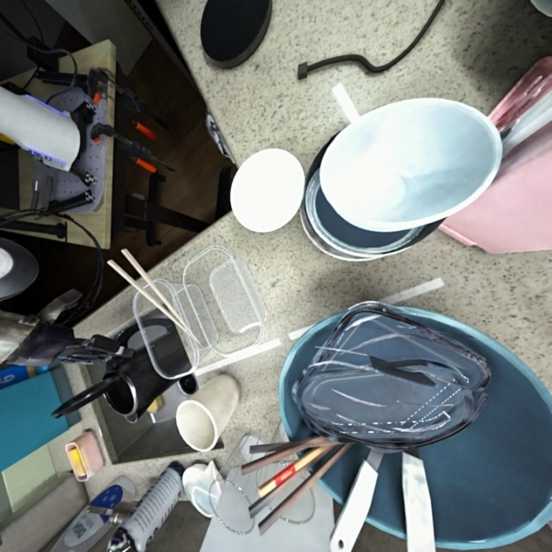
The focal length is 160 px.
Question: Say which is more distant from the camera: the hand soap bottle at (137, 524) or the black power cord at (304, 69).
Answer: hand soap bottle

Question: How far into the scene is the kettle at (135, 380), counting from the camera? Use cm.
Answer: 38.4

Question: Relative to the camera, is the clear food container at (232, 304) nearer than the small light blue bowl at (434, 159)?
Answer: nope

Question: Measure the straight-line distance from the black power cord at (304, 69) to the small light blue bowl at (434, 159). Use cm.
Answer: 27.2

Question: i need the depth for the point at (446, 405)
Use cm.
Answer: 16.5

